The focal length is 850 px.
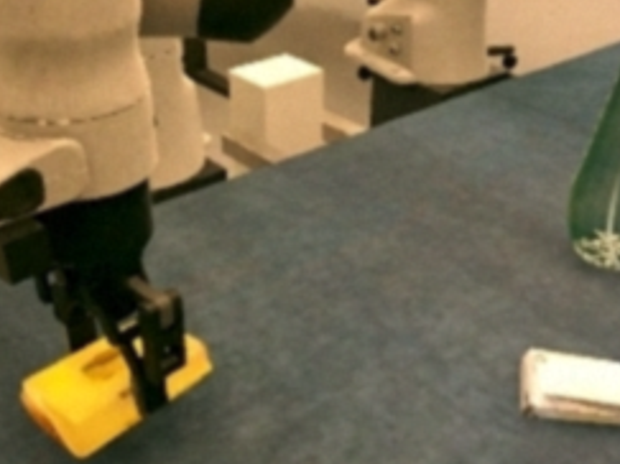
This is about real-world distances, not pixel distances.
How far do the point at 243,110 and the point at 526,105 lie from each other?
0.374m

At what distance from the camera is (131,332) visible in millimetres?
523

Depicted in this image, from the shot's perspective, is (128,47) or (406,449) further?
(406,449)

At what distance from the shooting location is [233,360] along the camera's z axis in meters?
0.675

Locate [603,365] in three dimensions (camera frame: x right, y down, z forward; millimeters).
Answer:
(223, 103, 640)

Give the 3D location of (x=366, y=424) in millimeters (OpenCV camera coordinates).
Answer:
(41, 142, 613)

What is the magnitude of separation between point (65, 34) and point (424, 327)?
0.409 metres

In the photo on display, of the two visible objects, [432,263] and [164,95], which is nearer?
[432,263]

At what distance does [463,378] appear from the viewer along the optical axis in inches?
25.88

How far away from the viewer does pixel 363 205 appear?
0.898 meters

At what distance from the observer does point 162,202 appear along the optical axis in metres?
0.904

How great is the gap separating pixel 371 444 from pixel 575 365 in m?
0.172

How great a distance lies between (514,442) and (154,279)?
356 mm

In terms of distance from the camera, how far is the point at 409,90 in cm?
122.1

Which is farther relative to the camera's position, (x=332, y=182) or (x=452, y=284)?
(x=332, y=182)

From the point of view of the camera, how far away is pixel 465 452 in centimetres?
58.9

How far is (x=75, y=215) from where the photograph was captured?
471 mm
